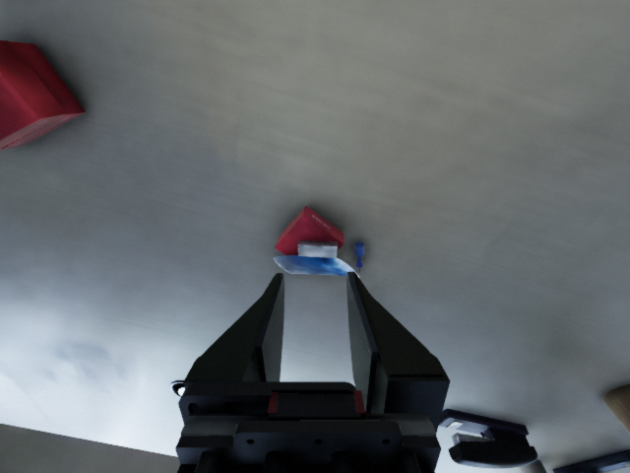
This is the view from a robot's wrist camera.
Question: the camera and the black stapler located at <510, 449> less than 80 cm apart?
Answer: yes

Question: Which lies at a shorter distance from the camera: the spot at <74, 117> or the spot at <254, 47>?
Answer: the spot at <254, 47>

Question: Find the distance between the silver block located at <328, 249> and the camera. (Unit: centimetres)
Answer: ~19.1 cm

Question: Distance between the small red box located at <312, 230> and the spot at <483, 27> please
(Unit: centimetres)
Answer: ~15.1 cm

